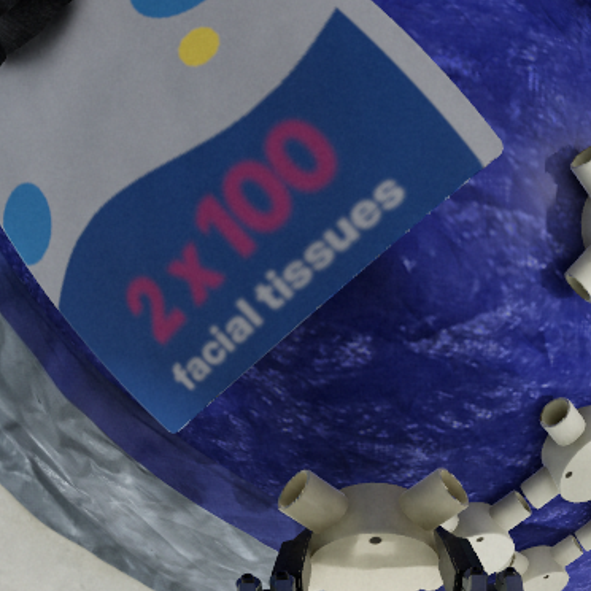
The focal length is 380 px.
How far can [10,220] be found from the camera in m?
0.108

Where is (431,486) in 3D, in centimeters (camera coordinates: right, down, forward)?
(6.0, 8.8, 15.0)

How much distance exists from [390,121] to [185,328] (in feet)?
0.256

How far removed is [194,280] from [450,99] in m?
0.082

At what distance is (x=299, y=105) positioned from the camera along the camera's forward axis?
0.086 meters

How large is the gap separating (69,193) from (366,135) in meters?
0.090

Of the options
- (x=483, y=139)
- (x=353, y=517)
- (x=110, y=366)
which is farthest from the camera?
(x=353, y=517)

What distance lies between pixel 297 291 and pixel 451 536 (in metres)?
0.142

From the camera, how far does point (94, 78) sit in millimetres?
91

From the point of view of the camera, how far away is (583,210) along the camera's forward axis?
0.171 meters

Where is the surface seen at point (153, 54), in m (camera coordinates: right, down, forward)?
(-0.043, -0.067, 0.088)

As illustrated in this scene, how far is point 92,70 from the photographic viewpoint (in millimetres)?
91

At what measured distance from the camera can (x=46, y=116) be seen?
0.097 meters

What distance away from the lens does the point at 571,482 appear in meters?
0.181

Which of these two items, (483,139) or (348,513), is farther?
(348,513)

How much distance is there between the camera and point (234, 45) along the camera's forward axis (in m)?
0.084

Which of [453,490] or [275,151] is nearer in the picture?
[275,151]
